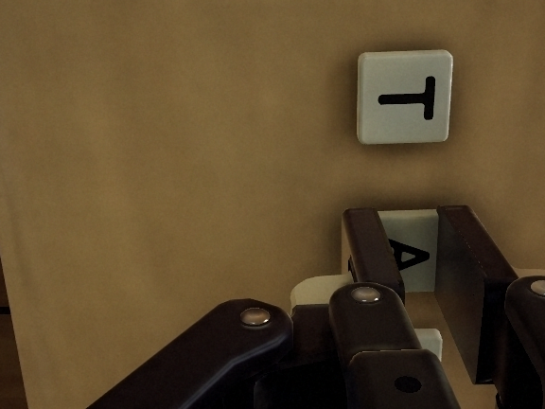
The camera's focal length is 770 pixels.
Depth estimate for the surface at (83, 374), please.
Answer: Looks like 0.19 m.
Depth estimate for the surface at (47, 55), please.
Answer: Looks like 0.16 m.
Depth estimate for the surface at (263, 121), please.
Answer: Looks like 0.16 m.
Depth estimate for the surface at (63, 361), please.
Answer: Looks like 0.19 m.
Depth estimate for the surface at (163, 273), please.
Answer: Looks like 0.18 m.
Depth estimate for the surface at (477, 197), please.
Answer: Looks like 0.17 m.
